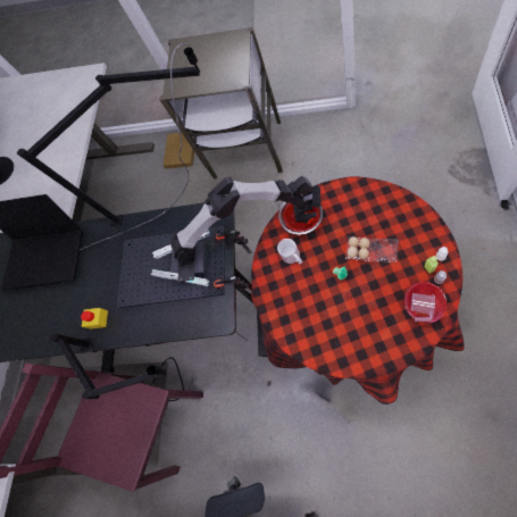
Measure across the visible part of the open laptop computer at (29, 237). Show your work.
Actual size ≈ 38.4 cm
Edges: (23, 197), (37, 286)
Size in pixels = √((37 − 23)² + (286 − 197)²) = 90 px
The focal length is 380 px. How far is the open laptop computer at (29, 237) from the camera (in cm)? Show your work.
Distance = focal length × actual size / size in pixels = 380 × 38.4 / 90 = 162.1 cm
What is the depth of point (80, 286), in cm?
163.0
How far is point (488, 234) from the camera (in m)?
2.39
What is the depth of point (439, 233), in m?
1.66
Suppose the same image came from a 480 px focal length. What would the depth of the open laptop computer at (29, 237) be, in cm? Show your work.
Distance = focal length × actual size / size in pixels = 480 × 38.4 / 90 = 204.8 cm
